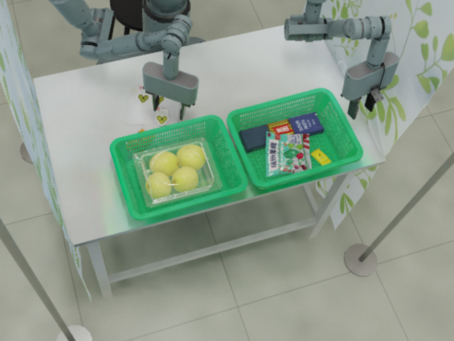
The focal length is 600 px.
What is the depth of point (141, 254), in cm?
244.8
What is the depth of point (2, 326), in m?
2.281
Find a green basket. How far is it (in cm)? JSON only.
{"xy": [320, 101], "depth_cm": 188.8}
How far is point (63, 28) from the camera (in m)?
2.999
